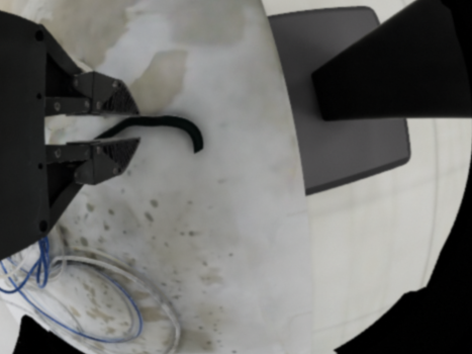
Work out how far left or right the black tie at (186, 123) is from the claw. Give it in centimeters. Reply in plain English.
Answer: For the black tie at (186, 123): 4.9 cm right.
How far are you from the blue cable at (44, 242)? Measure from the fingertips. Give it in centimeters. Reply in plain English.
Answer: Close to 20.7 cm.
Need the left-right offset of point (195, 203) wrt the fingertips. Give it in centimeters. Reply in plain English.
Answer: Roughly 5.4 cm right.
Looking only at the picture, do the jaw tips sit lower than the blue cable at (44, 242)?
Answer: No.
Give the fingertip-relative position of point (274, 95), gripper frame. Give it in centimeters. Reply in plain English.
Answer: 12.5 cm right, 2.7 cm up and 2.5 cm forward.
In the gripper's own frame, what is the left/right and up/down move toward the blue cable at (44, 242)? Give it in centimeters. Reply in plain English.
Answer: You'd move 15.1 cm left and 14.1 cm down.
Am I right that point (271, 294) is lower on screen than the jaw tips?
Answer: Yes.
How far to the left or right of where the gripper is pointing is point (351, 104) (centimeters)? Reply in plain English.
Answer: Looks like 33.3 cm right.
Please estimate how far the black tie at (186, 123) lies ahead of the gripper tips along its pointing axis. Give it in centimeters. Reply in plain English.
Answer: The black tie at (186, 123): 1.6 cm.
